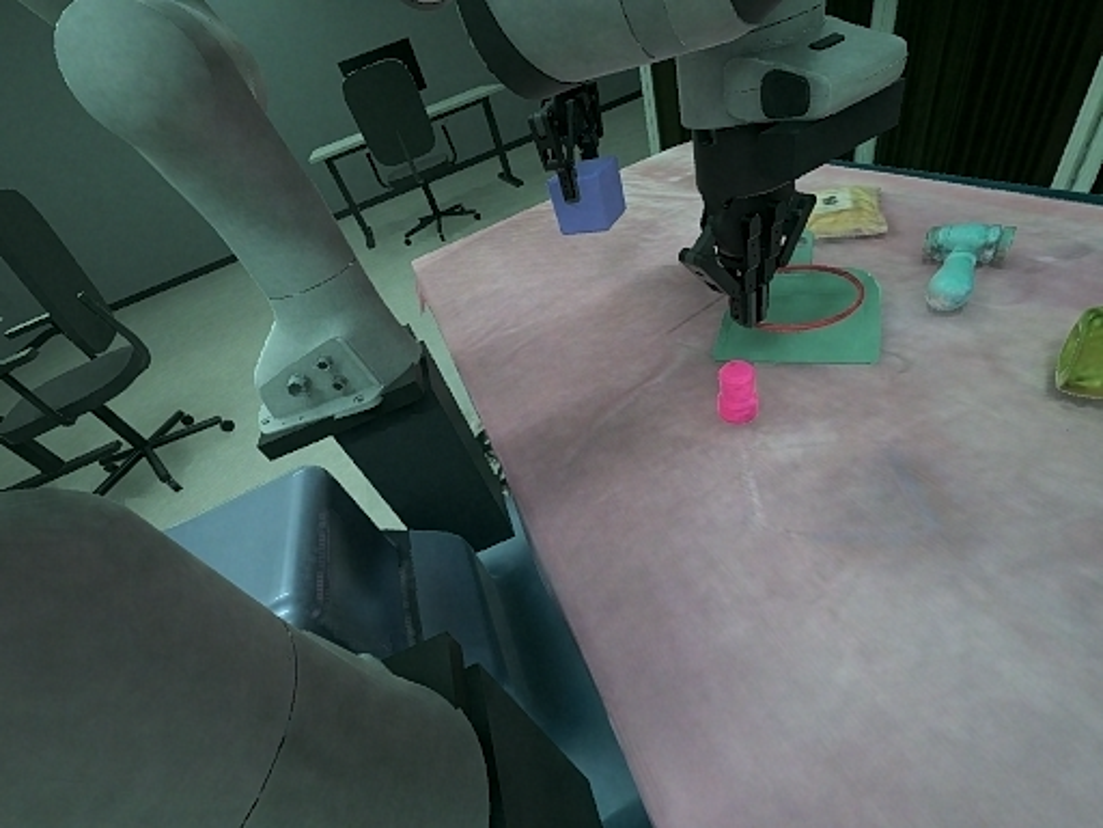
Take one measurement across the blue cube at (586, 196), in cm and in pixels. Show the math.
Real span ≈ 8.7 cm
Opposite edges: (580, 161), (593, 232)
Span in the image = sqrt((593 - 580)^2 + (232 - 161)^2) = 72 px
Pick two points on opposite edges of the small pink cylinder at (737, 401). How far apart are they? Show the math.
Real span ≈ 5.5 cm
Opposite edges: (737, 360), (737, 424)
Span in the image = 424 - 360 = 64 px
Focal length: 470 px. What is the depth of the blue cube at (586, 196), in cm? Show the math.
Depth = focal length * real span / span in the image = 470 * 8.7 / 72 = 56.8 cm
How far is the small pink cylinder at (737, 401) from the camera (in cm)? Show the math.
Depth = focal length * real span / span in the image = 470 * 5.5 / 64 = 40.4 cm
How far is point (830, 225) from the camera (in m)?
0.578
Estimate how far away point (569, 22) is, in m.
0.229
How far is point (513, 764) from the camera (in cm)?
29.6
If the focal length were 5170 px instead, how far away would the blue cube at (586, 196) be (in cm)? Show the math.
Depth = focal length * real span / span in the image = 5170 * 8.7 / 72 = 624.7 cm
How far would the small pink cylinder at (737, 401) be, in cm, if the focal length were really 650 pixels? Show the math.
Depth = focal length * real span / span in the image = 650 * 5.5 / 64 = 55.9 cm
